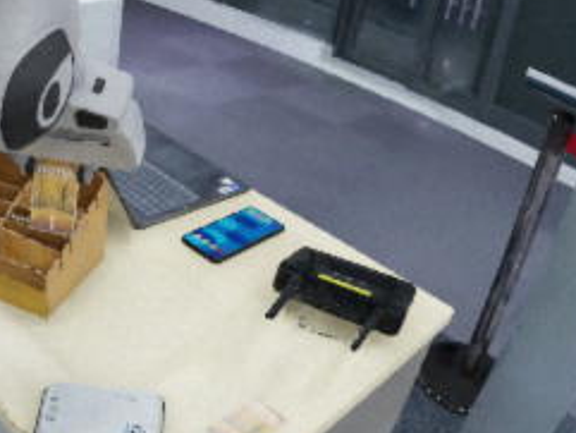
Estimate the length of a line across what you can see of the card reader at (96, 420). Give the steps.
Physical size ≈ 13.1 cm
Edge pixels: (38, 414), (161, 427)
Size in pixels = √((161 − 38)² + (427 − 414)²) = 124 px
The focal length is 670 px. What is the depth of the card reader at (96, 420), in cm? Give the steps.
Depth = focal length × physical size / size in pixels = 670 × 13.1 / 124 = 70.8 cm
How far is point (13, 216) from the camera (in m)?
0.844
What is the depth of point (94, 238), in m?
0.896
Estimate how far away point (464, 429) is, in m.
1.569
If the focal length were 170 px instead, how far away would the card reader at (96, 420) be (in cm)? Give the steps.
Depth = focal length × physical size / size in pixels = 170 × 13.1 / 124 = 18.0 cm
